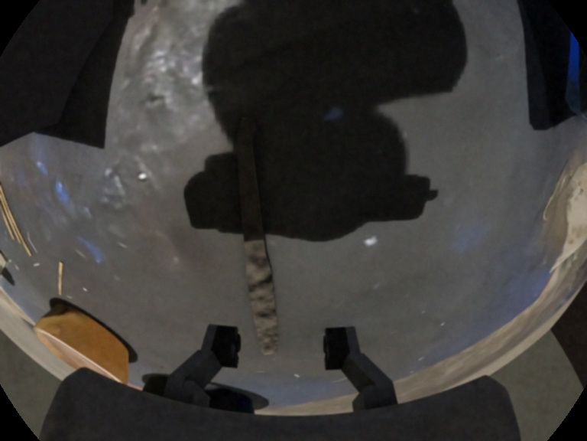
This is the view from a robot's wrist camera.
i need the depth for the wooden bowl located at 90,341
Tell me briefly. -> Roughly 249 millimetres.
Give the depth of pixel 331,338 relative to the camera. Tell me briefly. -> Depth: 98 millimetres.
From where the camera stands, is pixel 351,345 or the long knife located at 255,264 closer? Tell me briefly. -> Going with pixel 351,345.
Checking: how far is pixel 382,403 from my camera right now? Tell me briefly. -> Looks like 66 millimetres.
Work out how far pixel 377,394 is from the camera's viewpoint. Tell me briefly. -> Around 70 millimetres.
